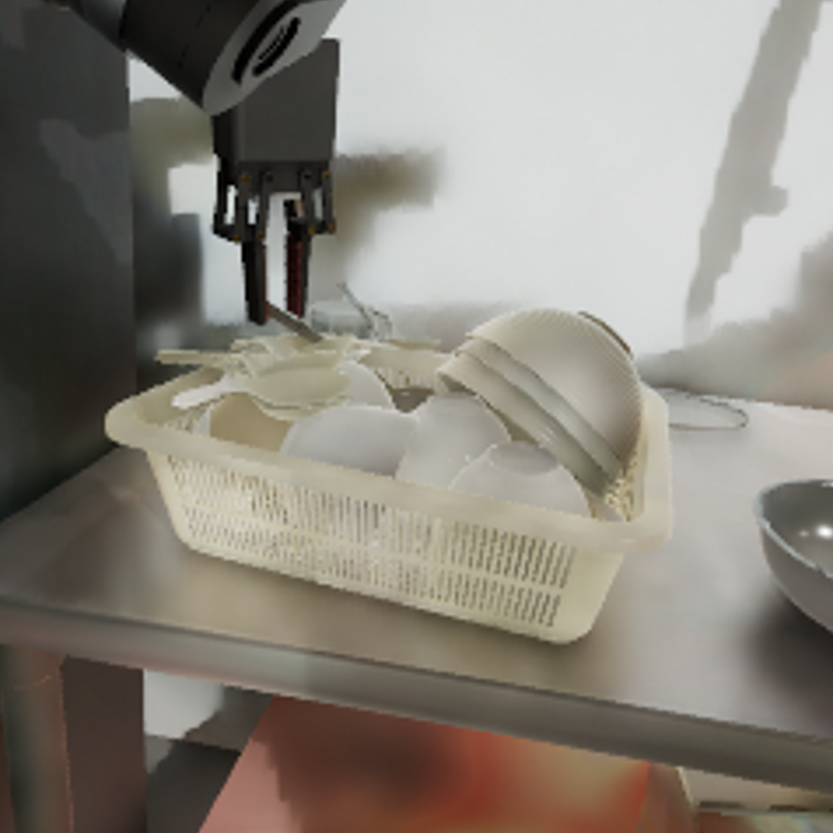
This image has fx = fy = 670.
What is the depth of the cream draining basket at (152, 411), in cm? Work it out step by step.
Real span ≈ 33.8 cm
Edges: (161, 494), (671, 519)
Apparent span = √((671 − 161)² + (519 − 494)²) = 511 px
Depth = focal length × real span / apparent span = 670 × 33.8 / 511 = 44.3 cm
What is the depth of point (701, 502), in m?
0.63
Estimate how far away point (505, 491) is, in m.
0.44
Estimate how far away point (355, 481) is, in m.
0.40
